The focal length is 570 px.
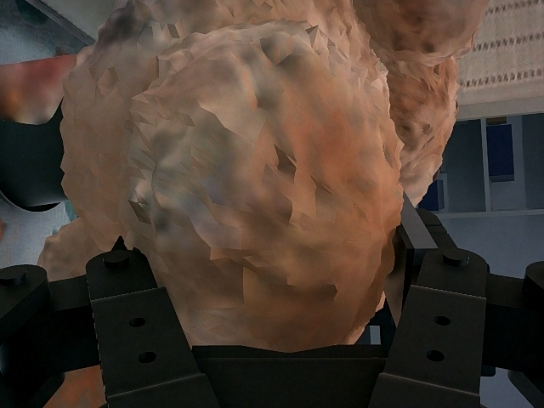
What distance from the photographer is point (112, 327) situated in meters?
0.085

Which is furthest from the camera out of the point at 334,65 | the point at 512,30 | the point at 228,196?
the point at 512,30

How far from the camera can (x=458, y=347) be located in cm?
8.0

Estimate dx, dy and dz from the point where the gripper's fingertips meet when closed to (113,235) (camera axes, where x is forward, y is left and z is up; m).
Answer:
(0.009, 0.049, -0.002)

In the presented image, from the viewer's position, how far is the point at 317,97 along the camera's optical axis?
11.0cm

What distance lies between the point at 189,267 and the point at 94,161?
0.203 feet

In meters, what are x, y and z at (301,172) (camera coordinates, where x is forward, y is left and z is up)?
(0.105, -0.005, 0.006)

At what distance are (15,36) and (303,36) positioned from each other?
0.366 meters

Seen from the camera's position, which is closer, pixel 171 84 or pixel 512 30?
pixel 171 84

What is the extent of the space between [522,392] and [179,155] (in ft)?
0.265

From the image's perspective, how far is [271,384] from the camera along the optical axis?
8.2 centimetres

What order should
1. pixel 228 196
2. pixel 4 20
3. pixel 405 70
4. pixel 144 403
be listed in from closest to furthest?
pixel 144 403
pixel 228 196
pixel 405 70
pixel 4 20

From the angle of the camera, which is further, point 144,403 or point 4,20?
point 4,20

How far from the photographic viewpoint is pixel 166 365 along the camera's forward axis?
0.253ft

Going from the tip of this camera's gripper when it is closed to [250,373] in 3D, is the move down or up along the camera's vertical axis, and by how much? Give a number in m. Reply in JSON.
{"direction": "down", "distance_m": 0.018}

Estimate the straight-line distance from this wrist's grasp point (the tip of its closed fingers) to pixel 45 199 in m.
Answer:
0.292

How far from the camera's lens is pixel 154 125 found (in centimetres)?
11.6

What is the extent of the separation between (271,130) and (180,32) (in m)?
0.070

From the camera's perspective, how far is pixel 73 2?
16.39 inches

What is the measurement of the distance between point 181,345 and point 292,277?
3.1 cm

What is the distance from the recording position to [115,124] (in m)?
0.152

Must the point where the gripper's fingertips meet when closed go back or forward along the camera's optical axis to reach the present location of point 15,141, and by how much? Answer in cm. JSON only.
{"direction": "forward", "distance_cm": 22.1}

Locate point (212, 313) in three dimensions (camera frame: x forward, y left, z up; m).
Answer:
(0.108, 0.011, -0.020)

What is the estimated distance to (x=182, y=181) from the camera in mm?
106

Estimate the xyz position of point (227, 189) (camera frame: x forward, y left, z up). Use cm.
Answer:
(10.1, 0.8, 0.3)

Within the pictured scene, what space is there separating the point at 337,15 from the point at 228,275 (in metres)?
0.122

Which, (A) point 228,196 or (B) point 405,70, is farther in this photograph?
(B) point 405,70
